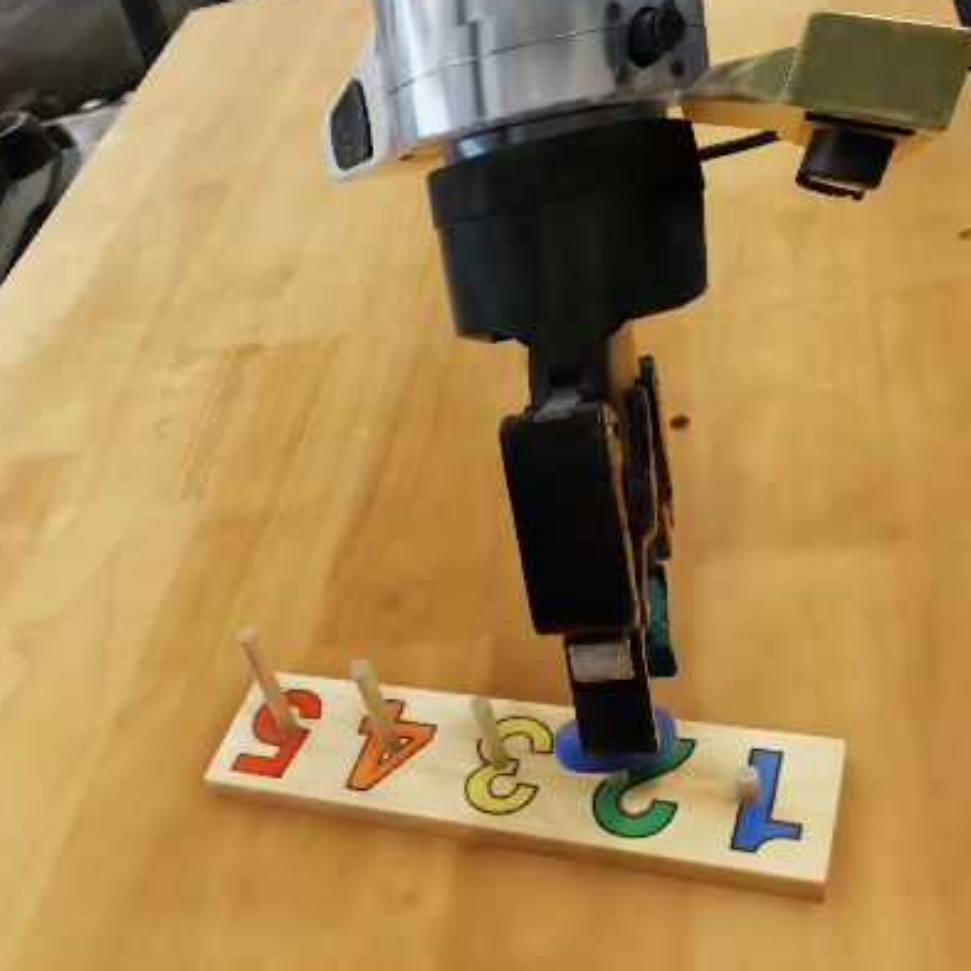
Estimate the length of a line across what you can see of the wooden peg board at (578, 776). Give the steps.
True size: about 21.3 cm
Opposite edges: (237, 714), (837, 823)
Apparent size = sqrt((837 - 237)^2 + (823 - 714)^2) = 610 px
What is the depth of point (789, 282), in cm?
59.6
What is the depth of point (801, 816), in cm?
38.2
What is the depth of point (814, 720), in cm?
41.9
